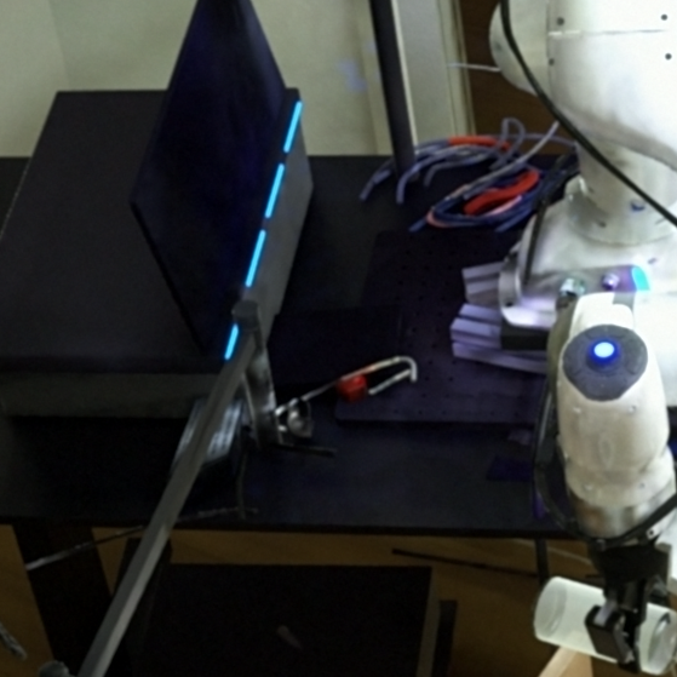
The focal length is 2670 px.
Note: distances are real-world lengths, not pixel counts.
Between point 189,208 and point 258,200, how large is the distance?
186mm

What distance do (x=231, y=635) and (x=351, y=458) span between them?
2.203ft

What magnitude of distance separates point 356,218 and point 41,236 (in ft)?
1.268

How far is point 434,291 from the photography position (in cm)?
292.8

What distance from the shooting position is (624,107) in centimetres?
215.5

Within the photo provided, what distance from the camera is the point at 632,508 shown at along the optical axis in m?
2.162

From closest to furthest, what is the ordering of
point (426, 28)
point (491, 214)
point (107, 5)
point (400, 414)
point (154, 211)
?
point (154, 211), point (400, 414), point (491, 214), point (426, 28), point (107, 5)

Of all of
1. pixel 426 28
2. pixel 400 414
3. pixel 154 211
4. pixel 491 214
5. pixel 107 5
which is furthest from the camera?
pixel 107 5

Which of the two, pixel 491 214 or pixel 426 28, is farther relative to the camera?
pixel 426 28

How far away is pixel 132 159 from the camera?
2.959 metres

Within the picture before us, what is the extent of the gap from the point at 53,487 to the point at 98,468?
0.170 ft

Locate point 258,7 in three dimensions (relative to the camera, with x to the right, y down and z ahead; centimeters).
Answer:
(-11.0, -45.4, 366.9)

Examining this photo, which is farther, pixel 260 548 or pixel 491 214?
pixel 260 548

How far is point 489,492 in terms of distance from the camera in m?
2.708

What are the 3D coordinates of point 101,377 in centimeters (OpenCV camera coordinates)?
(-25.2, 4.1, 282.2)

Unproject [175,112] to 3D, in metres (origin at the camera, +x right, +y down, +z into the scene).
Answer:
(-0.165, -0.229, 2.694)

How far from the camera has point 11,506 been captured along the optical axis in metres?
2.787

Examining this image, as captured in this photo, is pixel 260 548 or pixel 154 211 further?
pixel 260 548

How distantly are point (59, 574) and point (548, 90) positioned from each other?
0.946m

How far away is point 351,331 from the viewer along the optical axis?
2879 millimetres

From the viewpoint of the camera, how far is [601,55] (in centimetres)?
214.9

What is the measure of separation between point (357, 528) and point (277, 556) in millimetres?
983

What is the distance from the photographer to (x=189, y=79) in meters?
2.742
